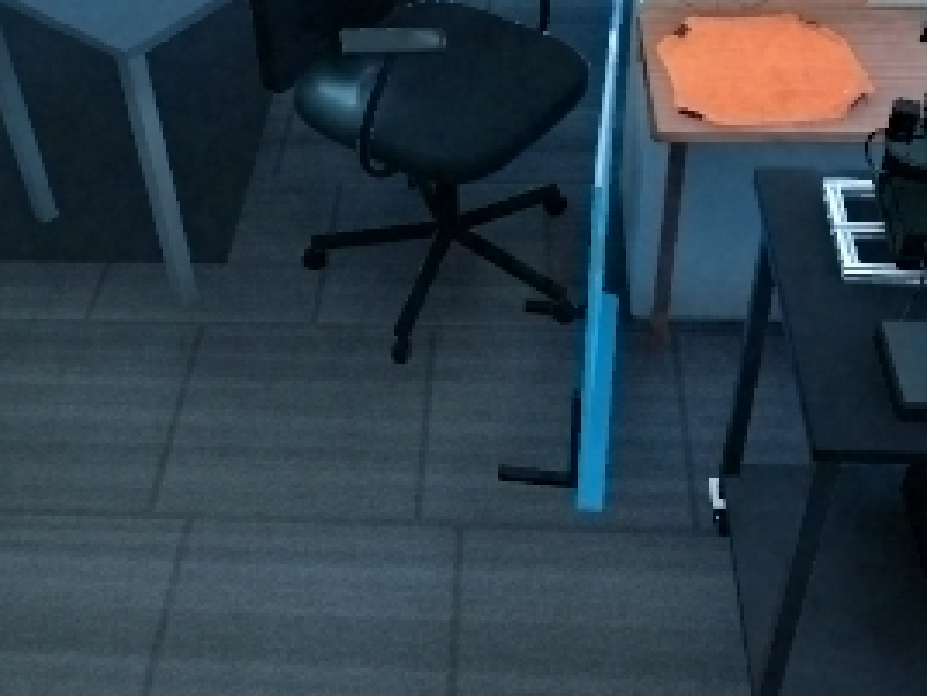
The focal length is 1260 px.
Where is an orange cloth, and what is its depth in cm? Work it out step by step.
Pixel: (745, 64)
Edge pixels: (668, 73), (861, 66)
Span in the image = √((861 - 668)² + (73 - 66)²) = 193 px
Physical span ≈ 29.8 cm
Distance from the camera = focal length × physical span / span in the image = 1260 × 29.8 / 193 = 194.5 cm
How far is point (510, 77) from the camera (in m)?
2.436
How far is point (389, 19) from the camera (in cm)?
262.7
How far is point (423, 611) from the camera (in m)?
2.141
